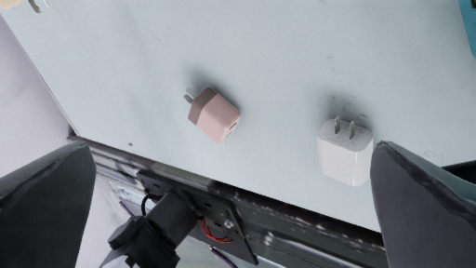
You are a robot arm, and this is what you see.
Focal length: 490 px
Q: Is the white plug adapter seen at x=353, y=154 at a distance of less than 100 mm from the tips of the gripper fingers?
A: no
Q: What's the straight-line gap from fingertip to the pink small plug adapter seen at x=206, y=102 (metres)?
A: 0.342 m
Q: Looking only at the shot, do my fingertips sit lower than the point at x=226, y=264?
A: no
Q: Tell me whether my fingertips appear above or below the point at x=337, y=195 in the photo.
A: above
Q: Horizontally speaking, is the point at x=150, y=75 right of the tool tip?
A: no
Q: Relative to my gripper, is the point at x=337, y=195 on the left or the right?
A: right
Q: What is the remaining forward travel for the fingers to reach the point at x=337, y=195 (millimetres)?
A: 149 mm
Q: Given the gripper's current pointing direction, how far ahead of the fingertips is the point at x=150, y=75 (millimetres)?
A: 296 mm
